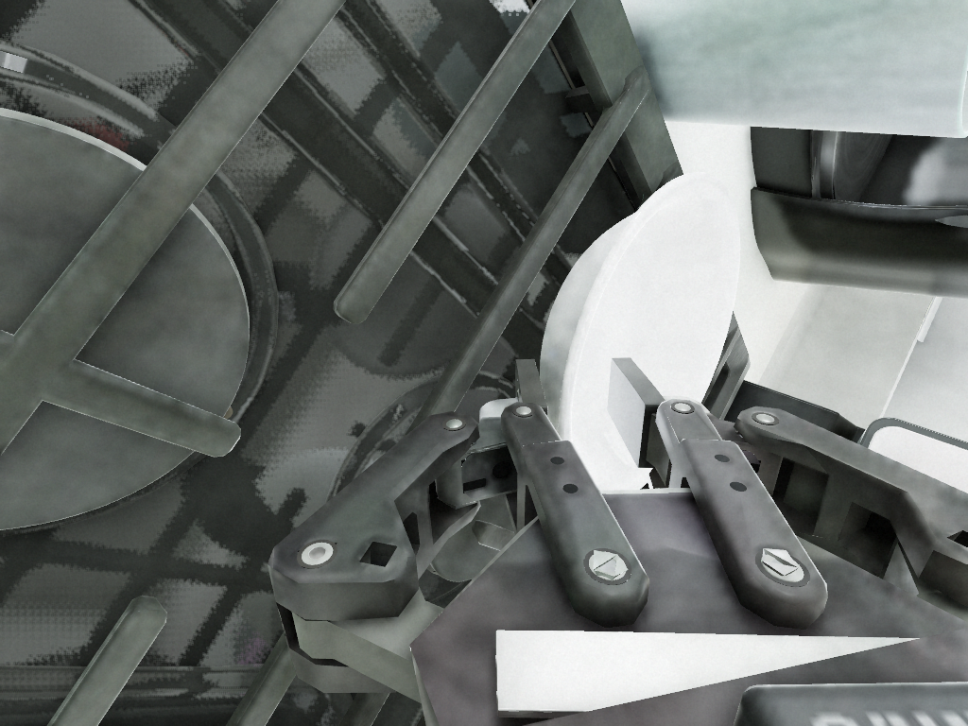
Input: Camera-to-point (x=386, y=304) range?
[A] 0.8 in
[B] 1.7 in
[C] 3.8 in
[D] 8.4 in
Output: D
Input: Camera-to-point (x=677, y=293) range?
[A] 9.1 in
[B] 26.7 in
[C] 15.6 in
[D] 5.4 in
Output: A
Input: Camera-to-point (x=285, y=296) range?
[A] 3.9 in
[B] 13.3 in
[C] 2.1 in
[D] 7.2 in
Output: D
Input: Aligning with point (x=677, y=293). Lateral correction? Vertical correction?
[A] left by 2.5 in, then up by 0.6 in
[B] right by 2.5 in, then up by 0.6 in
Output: B
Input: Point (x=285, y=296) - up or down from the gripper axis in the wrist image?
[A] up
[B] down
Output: A
